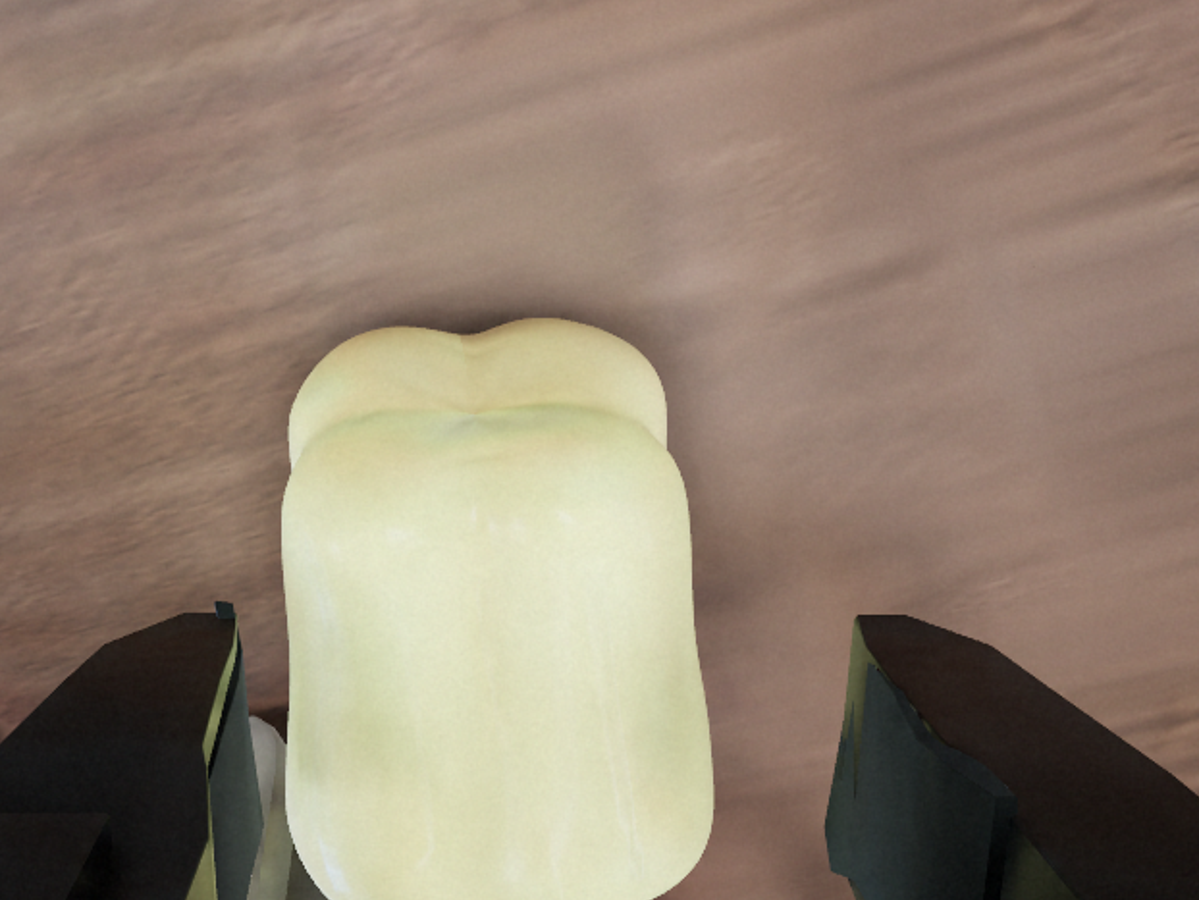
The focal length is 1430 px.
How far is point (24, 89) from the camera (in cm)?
13.2
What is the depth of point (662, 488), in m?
0.125
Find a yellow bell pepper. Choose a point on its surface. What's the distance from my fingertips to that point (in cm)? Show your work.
Where the fingertips would meet: at (550, 721), depth ~ 13.2 cm
Yellow bell pepper: at (475, 488), depth ~ 12.2 cm
Ahead = object depth - fingertip depth = 12.2 - 13.2 = -1.0 cm
Right of the fingertips ~ -0.7 cm
Down from the fingertips ~ -2.2 cm
Distance = sqrt(ahead**2 + right**2 + down**2) = sqrt((-1.0)**2 + (-0.7)**2 + (-2.2)**2) = 2.5 cm
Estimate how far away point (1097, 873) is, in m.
0.087
